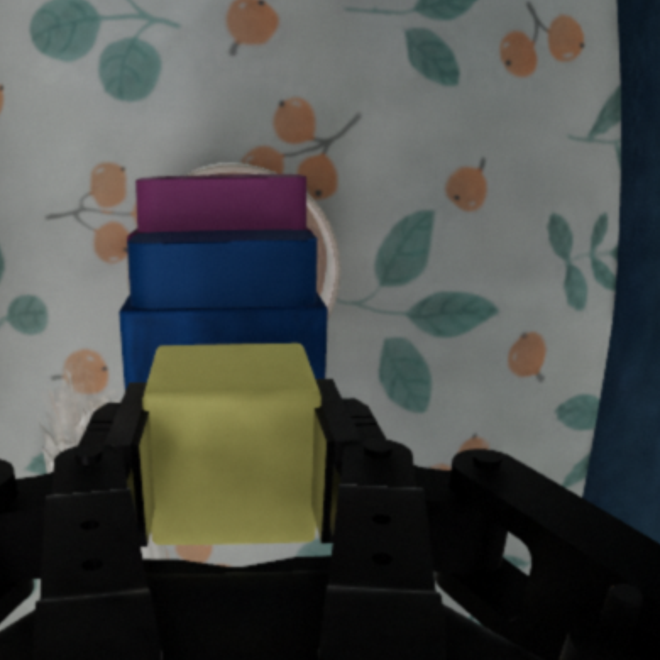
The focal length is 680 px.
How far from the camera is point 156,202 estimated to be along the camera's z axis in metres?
0.215

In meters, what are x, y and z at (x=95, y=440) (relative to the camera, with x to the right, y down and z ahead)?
(-0.046, 0.022, 0.125)

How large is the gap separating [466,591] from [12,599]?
0.078m

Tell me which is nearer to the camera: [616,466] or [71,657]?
[71,657]

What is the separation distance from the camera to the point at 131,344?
7.65 inches

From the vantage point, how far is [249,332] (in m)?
0.199

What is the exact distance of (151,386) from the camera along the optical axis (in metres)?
0.135

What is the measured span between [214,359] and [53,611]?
0.096m

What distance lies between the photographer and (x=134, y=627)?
5.8cm

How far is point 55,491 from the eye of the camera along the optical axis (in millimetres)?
95

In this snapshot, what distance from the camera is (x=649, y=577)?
0.079 metres

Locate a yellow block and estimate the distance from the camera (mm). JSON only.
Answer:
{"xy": [229, 478], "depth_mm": 137}

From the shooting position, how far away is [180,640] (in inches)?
2.67

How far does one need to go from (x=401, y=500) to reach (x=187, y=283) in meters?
0.123

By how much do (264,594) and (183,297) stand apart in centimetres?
13.0

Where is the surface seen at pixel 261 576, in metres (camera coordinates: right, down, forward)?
(-0.008, 0.031, 0.081)

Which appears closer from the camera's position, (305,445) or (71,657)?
(71,657)

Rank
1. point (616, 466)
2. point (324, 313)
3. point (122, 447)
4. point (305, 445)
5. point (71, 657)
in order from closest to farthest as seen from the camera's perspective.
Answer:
point (71, 657)
point (122, 447)
point (305, 445)
point (324, 313)
point (616, 466)
